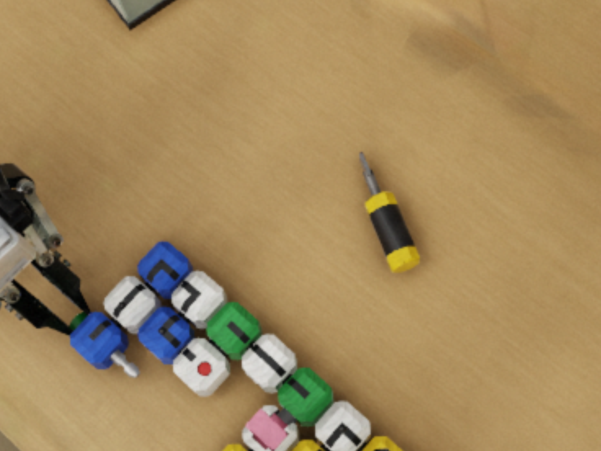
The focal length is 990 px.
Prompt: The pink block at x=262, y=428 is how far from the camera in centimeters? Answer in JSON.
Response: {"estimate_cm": 60.6}

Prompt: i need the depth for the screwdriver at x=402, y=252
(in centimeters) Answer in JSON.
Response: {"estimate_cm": 64.7}

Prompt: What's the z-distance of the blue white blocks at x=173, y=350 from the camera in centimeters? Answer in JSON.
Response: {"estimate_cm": 63.1}

